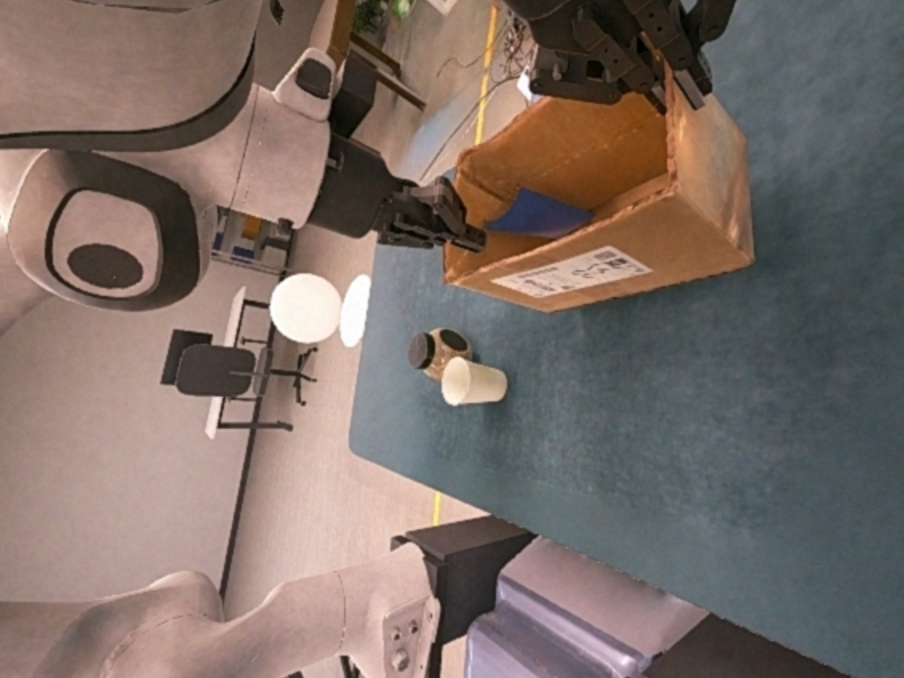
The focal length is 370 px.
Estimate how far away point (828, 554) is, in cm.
28.9
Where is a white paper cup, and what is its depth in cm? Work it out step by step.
Location: (477, 379)
Endpoints: (443, 376), (502, 396)
Apparent size = √((502 - 443)² + (396 - 376)²) = 62 px
True size ≈ 10.0 cm
Depth = focal length · true size / apparent size = 370 · 10.0 / 62 = 59.7 cm
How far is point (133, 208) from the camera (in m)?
0.214
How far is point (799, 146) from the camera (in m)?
0.353
